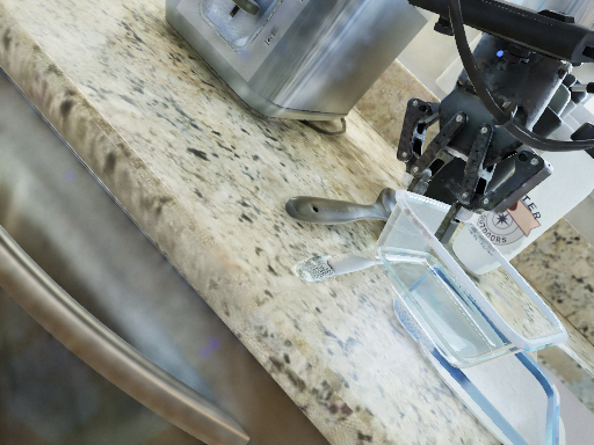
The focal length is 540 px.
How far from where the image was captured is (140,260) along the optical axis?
0.375m

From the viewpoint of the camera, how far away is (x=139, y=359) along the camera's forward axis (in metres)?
0.364

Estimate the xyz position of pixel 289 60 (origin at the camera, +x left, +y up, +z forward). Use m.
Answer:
(0.007, 0.156, 0.524)

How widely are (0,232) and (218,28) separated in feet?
0.958

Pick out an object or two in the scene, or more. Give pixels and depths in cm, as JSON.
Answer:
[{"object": "serving spoon", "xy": [320, 206], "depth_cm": 45.6}, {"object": "glass container", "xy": [436, 277], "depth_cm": 39.9}, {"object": "utensil", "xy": [321, 270], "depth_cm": 40.4}]

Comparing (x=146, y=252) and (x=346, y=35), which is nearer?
(x=146, y=252)

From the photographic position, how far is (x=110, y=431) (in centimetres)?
41.6

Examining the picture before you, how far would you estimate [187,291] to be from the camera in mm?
365

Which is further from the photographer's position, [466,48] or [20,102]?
[20,102]

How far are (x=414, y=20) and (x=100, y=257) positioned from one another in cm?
45.5

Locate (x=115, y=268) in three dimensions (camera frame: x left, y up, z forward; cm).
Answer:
(12.8, -3.2, 38.5)

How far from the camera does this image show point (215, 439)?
1.202ft

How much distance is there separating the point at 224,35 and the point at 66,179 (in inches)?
9.32

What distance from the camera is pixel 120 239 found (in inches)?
14.91

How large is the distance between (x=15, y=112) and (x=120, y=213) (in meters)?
0.114

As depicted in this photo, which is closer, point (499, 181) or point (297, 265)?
point (297, 265)

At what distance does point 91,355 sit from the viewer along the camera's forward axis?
14.11 inches

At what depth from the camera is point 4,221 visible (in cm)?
42.1
